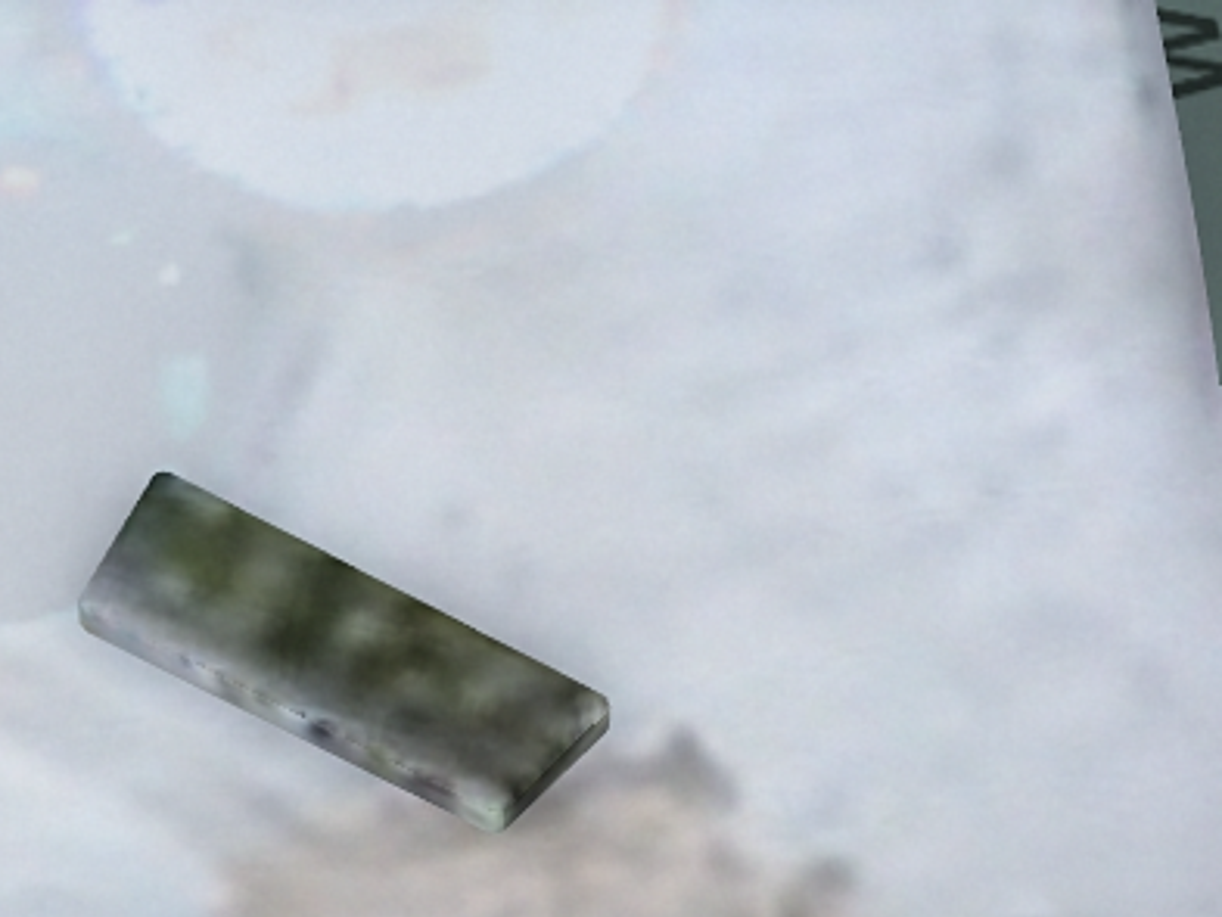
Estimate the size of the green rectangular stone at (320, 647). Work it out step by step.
True size ≈ 3.2 cm
Edge pixels: (112, 544), (565, 770)
Size in pixels = sqrt((565 - 112)^2 + (770 - 544)^2) = 506 px
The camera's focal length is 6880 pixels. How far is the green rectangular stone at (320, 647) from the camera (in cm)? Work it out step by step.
Distance = focal length * true size / size in pixels = 6880 * 3.2 / 506 = 43.5 cm
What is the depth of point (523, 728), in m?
0.43
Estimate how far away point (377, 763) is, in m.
0.43
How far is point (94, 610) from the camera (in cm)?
43.3
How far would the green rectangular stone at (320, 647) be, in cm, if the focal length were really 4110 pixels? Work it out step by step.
Distance = focal length * true size / size in pixels = 4110 * 3.2 / 506 = 26.0 cm
